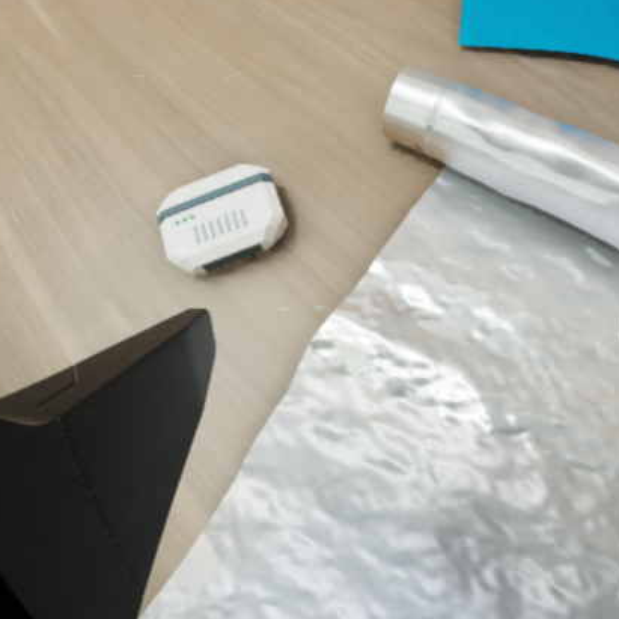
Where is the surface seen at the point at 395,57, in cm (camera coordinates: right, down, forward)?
(4.8, -14.6, 30.2)

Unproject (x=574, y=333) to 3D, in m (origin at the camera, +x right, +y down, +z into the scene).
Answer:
(0.115, 0.012, 0.225)

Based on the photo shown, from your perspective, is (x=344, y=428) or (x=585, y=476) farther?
(x=344, y=428)

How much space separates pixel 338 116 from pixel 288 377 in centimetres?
14.3

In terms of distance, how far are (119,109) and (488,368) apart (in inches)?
10.27

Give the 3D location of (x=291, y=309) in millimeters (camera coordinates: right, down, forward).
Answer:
(-9, 0, 268)

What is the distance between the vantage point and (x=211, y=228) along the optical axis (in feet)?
0.86

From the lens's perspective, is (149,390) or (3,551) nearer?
(3,551)

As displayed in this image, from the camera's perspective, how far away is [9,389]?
27.8 cm

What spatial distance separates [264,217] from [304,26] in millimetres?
145

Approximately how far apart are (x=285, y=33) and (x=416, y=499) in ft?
0.90

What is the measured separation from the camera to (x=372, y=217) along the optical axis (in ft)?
0.90

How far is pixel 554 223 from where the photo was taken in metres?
0.26

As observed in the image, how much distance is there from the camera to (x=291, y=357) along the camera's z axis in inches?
10.28

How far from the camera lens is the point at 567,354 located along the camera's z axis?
221 mm

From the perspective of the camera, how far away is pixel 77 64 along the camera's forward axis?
0.34 metres

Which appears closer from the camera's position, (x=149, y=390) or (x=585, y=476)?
(x=149, y=390)

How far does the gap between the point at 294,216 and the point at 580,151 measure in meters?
0.14

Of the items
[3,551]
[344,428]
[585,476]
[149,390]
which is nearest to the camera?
[3,551]

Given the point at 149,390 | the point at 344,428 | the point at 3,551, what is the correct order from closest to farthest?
the point at 3,551, the point at 149,390, the point at 344,428

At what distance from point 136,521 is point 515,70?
0.31 m

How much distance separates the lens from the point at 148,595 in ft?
0.78

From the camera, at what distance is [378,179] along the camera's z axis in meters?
0.28
